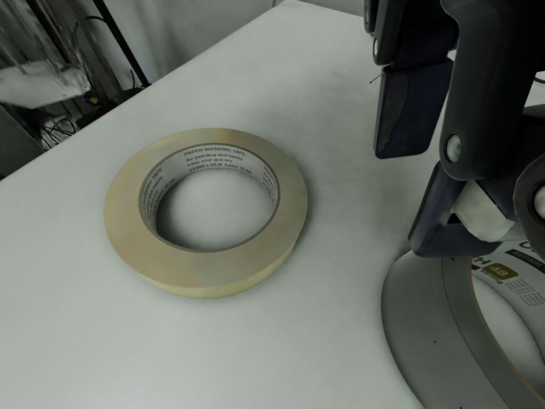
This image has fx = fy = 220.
which is deeper the spot at pixel [322, 223] or the spot at pixel [157, 125] Answer: Looks like the spot at pixel [157, 125].
which is deeper the spot at pixel [258, 89] or the spot at pixel [236, 215] Answer: Looks like the spot at pixel [258, 89].
which is deeper the spot at pixel [174, 286] or the beige masking tape roll near [199, 149] Answer: Looks like the beige masking tape roll near [199, 149].
Guess how far the spot at pixel [14, 235] is from the lens. Answer: 12.8 cm from the camera.
